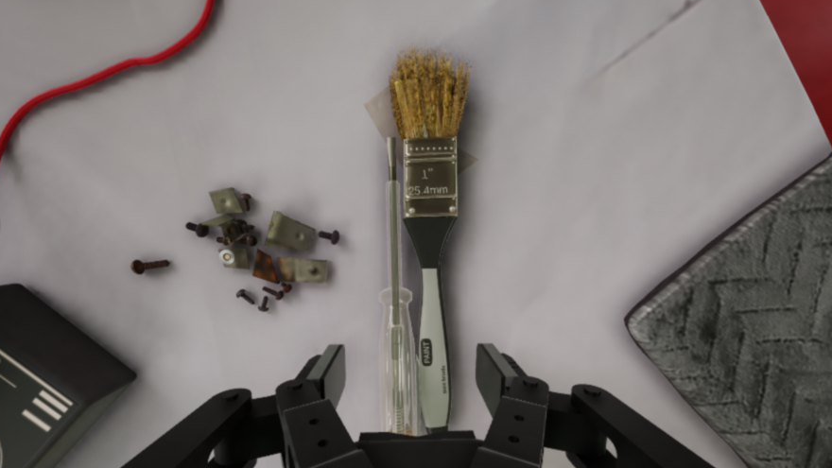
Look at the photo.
(1) The gripper should point straight at the small metal bracket at (222, 204). How far must it move in each in-plane direction, in centimetres? Reply in plain English.
Solution: 9.3 centimeters to the left and 7.7 centimeters up in the gripper's frame.
(2) Point (106, 330), left of the hand or right of it? Answer in a sentence.
Solution: That's left.
(3) Estimate the vertical offset, in the end effector's frame, from the end-effector axis to the paintbrush at (431, 93). Measure in centimetres. Tell me briefly.
Solution: 12.5 centimeters up relative to the gripper axis.
(4) Would the hand remain short of the small metal bracket at (222, 204) following a 3 centimeters forward move along its axis? (yes/no)
Solution: no
(5) What's the camera depth reading for the paintbrush at (431, 93), in centimetres? Answer in a sentence.
Solution: The camera is 13.8 centimeters from the paintbrush at (431, 93).
(6) Do you need to move left to be aligned with point (179, 292)? (yes/no)
Solution: yes
